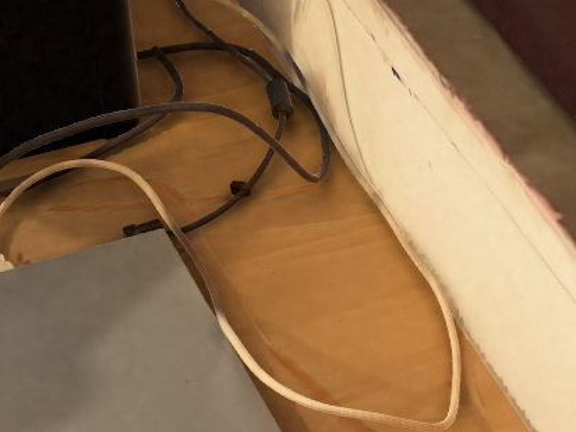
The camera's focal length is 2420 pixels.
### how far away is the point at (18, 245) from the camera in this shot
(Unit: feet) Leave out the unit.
4.5

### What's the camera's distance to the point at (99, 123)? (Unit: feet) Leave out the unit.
4.2

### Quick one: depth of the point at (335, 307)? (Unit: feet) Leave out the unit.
4.3

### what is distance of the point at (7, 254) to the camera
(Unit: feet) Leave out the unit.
4.5

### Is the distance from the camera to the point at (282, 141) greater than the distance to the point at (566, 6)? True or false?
true

